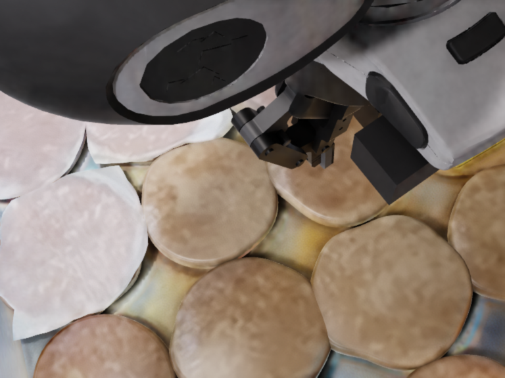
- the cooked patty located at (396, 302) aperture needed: 0.100m
